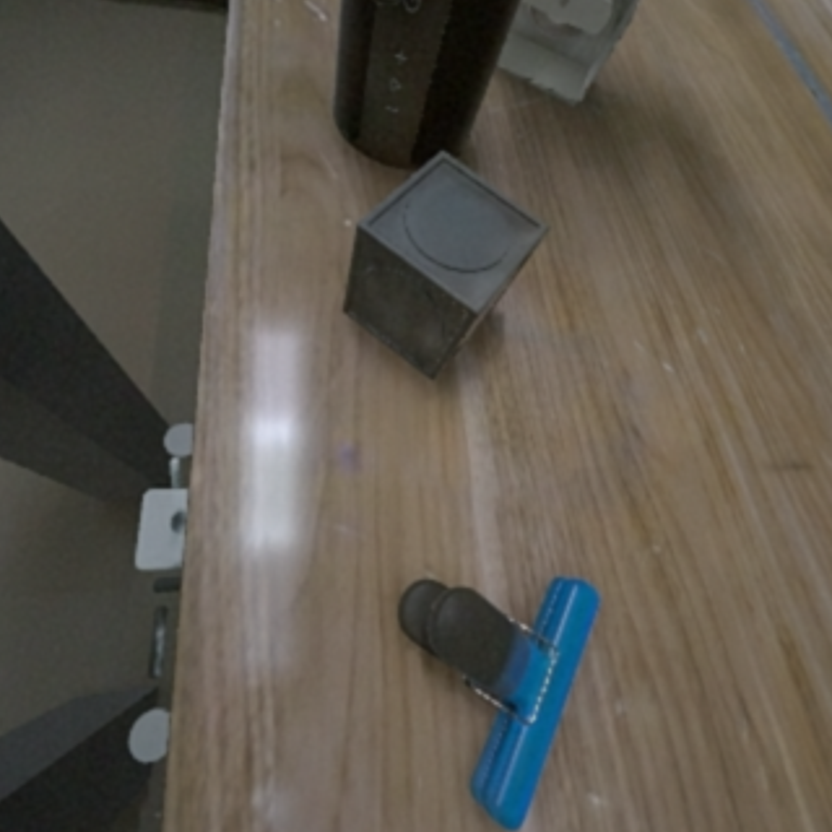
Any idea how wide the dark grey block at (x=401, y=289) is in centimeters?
5.8 cm, roughly.

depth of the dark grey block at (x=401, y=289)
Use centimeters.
Roughly 16.3 cm from the viewpoint.

